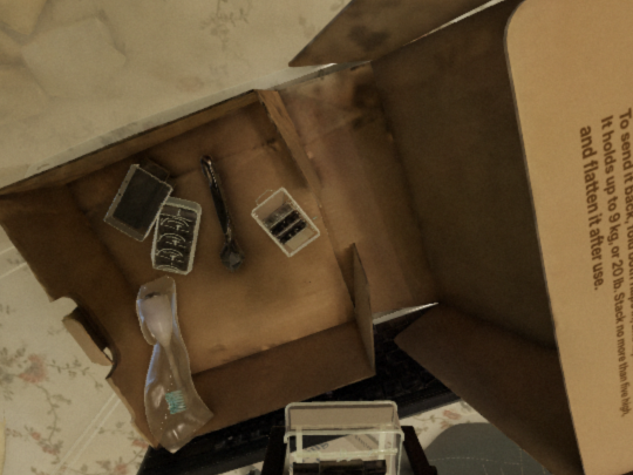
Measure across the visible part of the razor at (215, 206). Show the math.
True span ≈ 12.6 cm
Endpoints: (200, 158), (236, 269)
Span in pixels = √((236 − 200)² + (269 − 158)²) = 117 px
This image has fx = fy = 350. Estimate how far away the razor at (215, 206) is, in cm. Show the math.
Distance = focal length × true span ÷ span in pixels = 350 × 12.6 ÷ 117 = 37.7 cm
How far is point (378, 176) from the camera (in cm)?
36.8
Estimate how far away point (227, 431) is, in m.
0.368
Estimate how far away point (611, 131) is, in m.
0.130
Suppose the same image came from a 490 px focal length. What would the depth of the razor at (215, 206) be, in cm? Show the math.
Distance = focal length × true span ÷ span in pixels = 490 × 12.6 ÷ 117 = 52.8 cm
